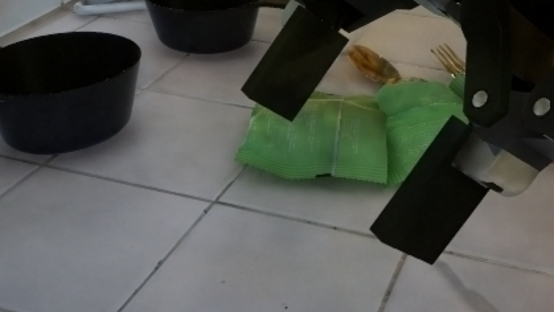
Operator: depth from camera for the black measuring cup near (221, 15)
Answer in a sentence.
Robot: Measured from the camera, the black measuring cup near (221, 15) is 59.9cm away.
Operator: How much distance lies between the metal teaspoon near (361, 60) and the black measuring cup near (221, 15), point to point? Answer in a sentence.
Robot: A string stretched from the metal teaspoon near (361, 60) to the black measuring cup near (221, 15) would measure 11.0cm.
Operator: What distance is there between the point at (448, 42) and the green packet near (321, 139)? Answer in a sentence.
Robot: Taking depth into account, the point at (448, 42) and the green packet near (321, 139) are 22.3cm apart.
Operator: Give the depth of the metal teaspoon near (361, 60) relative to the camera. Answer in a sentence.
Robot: The range from the camera to the metal teaspoon near (361, 60) is 59.0cm.
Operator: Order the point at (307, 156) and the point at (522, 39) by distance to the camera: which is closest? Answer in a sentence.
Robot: Comparing the point at (307, 156) with the point at (522, 39), the nearer to the camera is the point at (522, 39).
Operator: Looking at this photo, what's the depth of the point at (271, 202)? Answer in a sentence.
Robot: The point at (271, 202) lies at roughly 44.7cm from the camera.
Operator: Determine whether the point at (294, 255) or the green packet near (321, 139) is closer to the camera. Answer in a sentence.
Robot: Comparing the point at (294, 255) with the green packet near (321, 139), the nearer to the camera is the point at (294, 255).
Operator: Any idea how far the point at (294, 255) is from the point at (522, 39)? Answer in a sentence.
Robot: Going straight from the point at (294, 255) to the point at (522, 39) covers 22.7cm.
